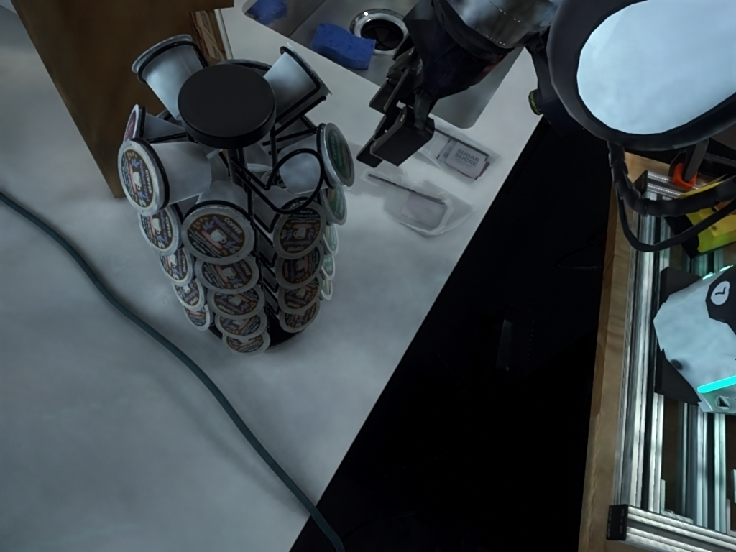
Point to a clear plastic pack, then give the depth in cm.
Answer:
(453, 154), 80.3 cm

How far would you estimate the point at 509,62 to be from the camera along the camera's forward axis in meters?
1.13

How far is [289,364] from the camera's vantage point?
65.7 centimetres

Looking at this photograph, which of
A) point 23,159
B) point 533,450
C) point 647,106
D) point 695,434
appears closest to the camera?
point 647,106

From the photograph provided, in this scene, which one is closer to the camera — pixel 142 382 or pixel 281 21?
pixel 142 382

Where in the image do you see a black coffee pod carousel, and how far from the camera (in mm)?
(218, 111), 376 mm

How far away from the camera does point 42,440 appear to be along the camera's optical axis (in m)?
0.59

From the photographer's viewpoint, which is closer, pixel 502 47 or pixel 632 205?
pixel 632 205

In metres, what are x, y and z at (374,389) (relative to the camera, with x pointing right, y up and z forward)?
(0.008, -0.132, 0.656)

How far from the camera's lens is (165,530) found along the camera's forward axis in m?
0.57

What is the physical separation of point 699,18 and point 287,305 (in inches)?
15.54

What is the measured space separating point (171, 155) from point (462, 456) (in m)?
1.29

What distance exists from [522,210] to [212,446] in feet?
4.73

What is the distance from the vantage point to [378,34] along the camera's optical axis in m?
1.17

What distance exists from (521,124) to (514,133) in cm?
2.1

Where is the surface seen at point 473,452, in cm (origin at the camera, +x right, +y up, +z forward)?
(27.8, -46.5, 148.6)

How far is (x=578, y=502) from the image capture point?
1.46m

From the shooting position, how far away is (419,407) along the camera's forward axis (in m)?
1.52

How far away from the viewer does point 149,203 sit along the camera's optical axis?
372mm

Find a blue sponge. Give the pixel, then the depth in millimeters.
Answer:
(326, 38), 1072 millimeters
